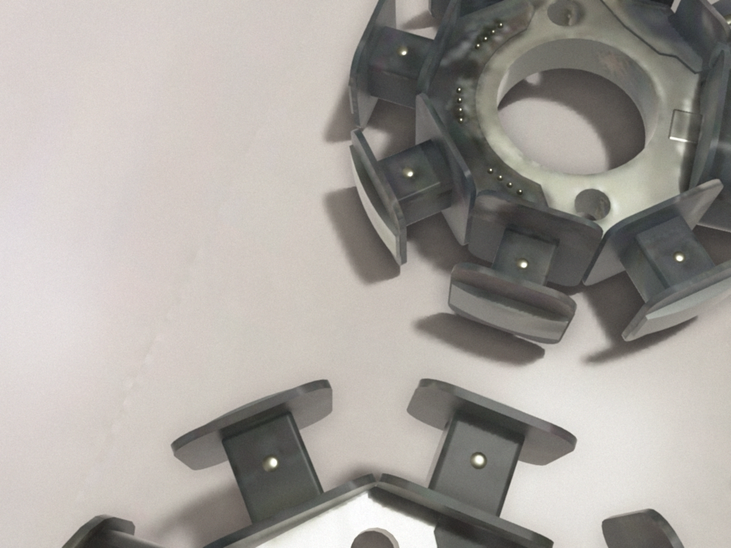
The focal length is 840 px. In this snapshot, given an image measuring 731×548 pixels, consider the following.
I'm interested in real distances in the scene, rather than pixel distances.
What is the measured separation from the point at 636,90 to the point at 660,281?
0.043 meters

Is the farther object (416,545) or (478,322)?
(478,322)

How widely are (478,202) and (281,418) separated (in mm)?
56

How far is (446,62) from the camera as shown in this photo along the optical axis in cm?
16.1

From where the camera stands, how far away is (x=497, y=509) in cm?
10.6

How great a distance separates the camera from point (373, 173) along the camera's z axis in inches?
5.82

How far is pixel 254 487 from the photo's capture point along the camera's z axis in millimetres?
106

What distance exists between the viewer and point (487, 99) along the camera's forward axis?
0.518 ft

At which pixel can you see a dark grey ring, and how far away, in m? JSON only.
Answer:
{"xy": [487, 467], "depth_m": 0.108}

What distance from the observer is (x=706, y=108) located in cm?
15.3

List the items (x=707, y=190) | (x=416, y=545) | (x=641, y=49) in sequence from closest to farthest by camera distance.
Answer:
(x=416, y=545)
(x=707, y=190)
(x=641, y=49)

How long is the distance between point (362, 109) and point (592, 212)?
0.162 feet

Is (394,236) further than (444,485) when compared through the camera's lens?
Yes

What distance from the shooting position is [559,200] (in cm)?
14.9

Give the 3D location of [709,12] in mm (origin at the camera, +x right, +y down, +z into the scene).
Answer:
(62, -47, 153)

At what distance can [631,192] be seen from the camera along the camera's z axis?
0.489 ft

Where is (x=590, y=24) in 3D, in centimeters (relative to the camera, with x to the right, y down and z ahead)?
(4.3, -4.8, 16.3)

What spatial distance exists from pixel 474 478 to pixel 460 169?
57mm
